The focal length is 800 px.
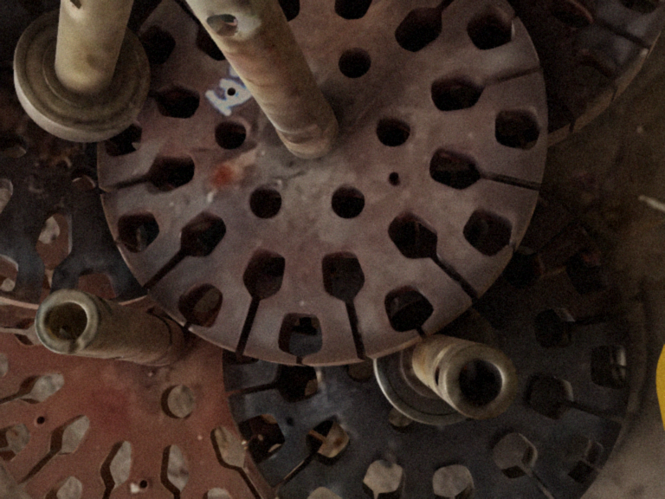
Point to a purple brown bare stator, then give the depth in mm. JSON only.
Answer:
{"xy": [309, 152], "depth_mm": 233}

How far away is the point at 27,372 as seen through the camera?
0.944 ft

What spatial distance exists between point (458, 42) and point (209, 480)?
170 millimetres

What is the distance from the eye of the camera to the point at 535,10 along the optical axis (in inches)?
9.79

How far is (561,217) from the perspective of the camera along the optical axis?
27.2cm

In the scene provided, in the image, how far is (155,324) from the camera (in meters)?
0.251

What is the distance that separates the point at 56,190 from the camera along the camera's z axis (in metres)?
0.258

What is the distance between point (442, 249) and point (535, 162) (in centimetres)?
3.6

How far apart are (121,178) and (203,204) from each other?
0.095 feet

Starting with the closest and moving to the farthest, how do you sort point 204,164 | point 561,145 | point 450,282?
1. point 450,282
2. point 204,164
3. point 561,145

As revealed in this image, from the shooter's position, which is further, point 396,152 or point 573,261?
point 573,261

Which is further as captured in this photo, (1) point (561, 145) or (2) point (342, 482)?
(1) point (561, 145)

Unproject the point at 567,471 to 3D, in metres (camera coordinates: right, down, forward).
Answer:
(0.087, 0.083, 0.297)

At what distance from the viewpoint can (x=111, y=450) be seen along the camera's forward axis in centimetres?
28.3

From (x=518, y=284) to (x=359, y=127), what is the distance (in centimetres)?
9.7

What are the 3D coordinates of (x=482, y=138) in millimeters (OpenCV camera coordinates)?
(43, -32, 230)

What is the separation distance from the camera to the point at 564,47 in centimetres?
24.5

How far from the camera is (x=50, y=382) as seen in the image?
1.118 feet
